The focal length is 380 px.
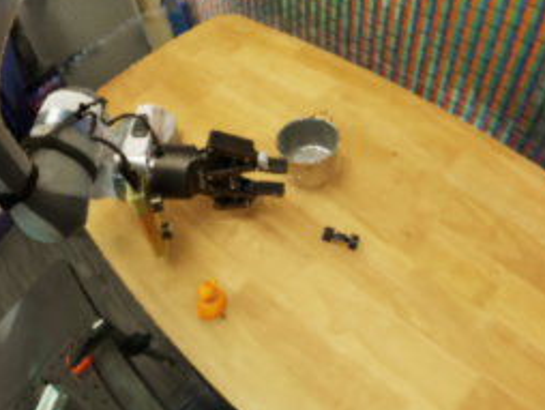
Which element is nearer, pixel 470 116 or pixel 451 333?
pixel 451 333

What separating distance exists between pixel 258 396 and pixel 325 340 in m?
0.110

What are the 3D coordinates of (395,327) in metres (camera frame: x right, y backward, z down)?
(0.152, -0.447, 0.155)

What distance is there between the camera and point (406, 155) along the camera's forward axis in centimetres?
59.7

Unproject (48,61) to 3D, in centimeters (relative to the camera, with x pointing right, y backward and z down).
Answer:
(-111.4, -156.4, -67.5)

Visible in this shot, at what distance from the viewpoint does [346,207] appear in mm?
559

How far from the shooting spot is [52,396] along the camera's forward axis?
1.391ft

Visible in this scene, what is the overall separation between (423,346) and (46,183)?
1.542 feet

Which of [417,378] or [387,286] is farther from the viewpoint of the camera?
[387,286]

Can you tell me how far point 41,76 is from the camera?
150.3cm

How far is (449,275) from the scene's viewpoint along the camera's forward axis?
471mm

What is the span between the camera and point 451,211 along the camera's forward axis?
0.525 m

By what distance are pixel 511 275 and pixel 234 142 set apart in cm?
41.5

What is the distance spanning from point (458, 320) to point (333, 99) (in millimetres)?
454

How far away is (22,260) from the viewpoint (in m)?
1.562

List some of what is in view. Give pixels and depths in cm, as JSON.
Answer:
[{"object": "metal pot", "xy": [314, 151], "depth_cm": 62.7}, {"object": "orange toy duck", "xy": [207, 295], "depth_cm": 46.4}]

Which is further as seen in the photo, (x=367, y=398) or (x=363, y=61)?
(x=363, y=61)

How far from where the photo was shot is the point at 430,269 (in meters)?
0.481
